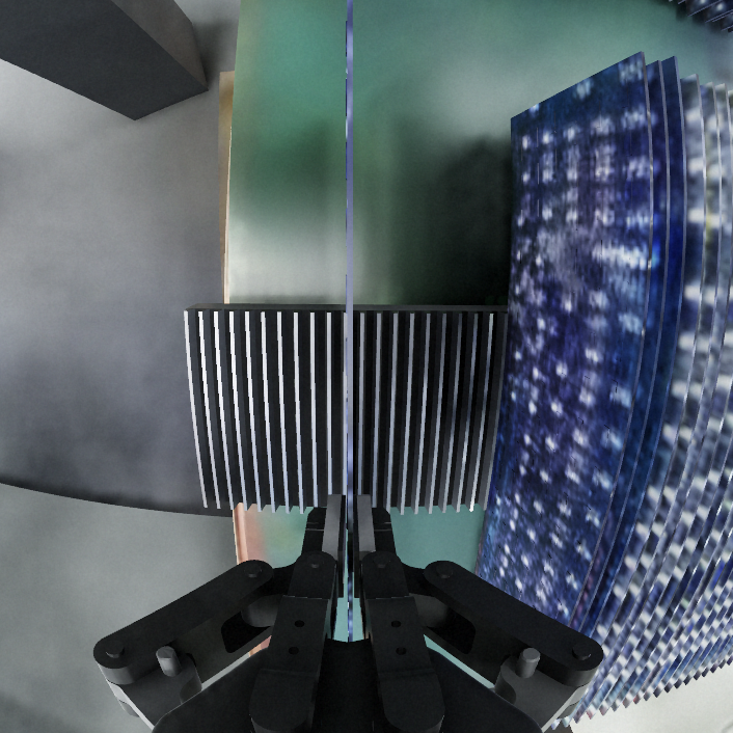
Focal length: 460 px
Checking the surface at (645, 235) against the surface at (308, 343), the farther from the camera turns out to be the surface at (308, 343).
Of the surface at (293, 323) and the blue board at (349, 364), the one sitting further away is the surface at (293, 323).
The estimated depth of the surface at (333, 678) from the camera is 9.0 centimetres.
The distance from the surface at (308, 343) to the surface at (293, 323) is 1.5 centimetres.
